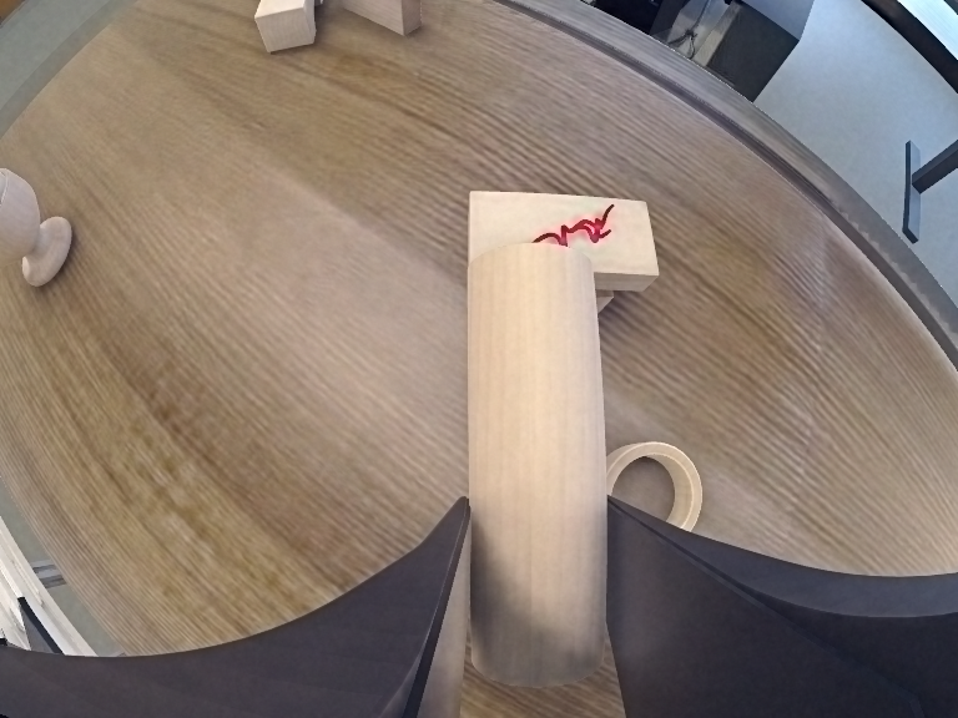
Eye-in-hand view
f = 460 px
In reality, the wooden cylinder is 28 millimeters wide.
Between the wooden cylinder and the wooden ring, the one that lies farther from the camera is the wooden ring.
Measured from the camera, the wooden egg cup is 129 millimeters away.
